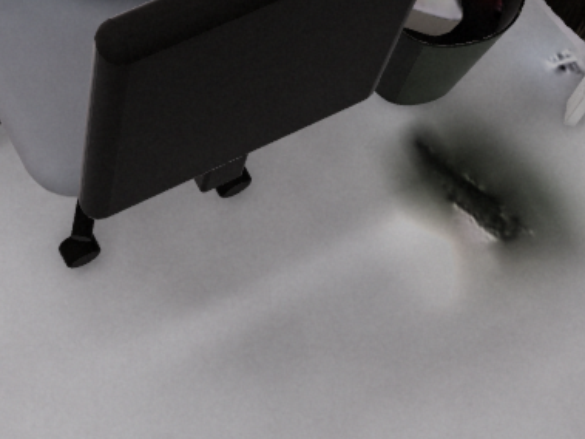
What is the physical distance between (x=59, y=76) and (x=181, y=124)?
35.9 centimetres

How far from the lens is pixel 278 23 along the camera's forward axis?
1790mm

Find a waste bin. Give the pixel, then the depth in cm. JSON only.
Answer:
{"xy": [426, 74], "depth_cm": 262.1}

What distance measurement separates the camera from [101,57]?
1.69 meters

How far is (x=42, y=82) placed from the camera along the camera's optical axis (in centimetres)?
221.3

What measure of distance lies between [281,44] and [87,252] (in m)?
0.81

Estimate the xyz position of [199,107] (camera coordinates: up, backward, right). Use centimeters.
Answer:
(12.0, -189.5, -9.9)

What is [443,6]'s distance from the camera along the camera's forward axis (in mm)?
2508

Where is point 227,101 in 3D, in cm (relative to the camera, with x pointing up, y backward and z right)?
(12.8, -192.3, -7.0)

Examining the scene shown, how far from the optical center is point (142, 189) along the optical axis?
2.05 metres

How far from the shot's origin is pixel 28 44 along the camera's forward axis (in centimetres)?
222.9

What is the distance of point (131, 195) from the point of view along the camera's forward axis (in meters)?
2.05

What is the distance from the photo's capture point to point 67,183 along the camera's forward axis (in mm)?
2180

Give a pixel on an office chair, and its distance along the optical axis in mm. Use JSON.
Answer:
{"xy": [198, 61], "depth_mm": 1769}
